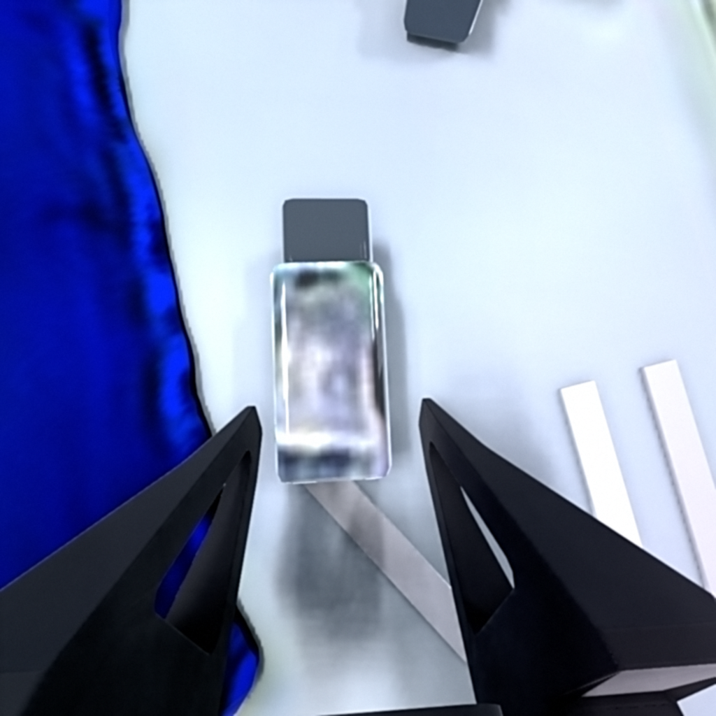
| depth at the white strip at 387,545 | 0.129 m |
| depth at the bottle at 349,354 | 0.099 m |
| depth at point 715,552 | 0.135 m |
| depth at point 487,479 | 0.065 m |
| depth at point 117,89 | 0.134 m |
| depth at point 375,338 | 0.100 m |
